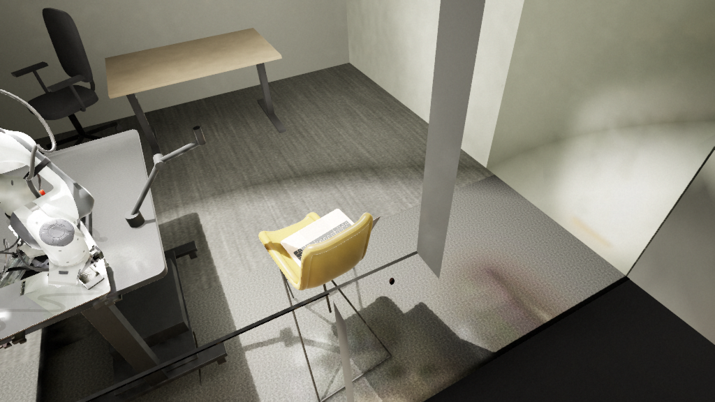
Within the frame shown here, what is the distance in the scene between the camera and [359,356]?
6.654 feet

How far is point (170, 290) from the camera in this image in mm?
2125

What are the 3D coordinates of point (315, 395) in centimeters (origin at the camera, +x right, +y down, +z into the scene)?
(-20.1, 94.3, 189.1)

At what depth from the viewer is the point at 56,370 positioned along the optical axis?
203.6cm

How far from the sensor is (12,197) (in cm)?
123.4

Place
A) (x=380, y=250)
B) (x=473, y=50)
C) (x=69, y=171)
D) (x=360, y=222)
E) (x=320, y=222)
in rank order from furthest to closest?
(x=380, y=250), (x=69, y=171), (x=320, y=222), (x=360, y=222), (x=473, y=50)

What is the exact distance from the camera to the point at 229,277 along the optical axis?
244.2cm

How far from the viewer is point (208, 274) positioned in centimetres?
246.4

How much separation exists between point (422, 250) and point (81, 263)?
0.995 m

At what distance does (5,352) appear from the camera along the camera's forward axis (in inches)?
83.59

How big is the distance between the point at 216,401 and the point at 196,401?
96 millimetres

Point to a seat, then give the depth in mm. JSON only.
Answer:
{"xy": [343, 245], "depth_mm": 1293}

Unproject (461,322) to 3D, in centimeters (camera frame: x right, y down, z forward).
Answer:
(57.1, 67.1, 214.8)

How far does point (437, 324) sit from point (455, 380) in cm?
31.1

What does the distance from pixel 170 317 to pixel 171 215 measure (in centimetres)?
109.6

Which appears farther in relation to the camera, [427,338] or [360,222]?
[427,338]

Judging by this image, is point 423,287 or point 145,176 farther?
point 423,287

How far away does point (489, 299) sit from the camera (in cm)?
225.3
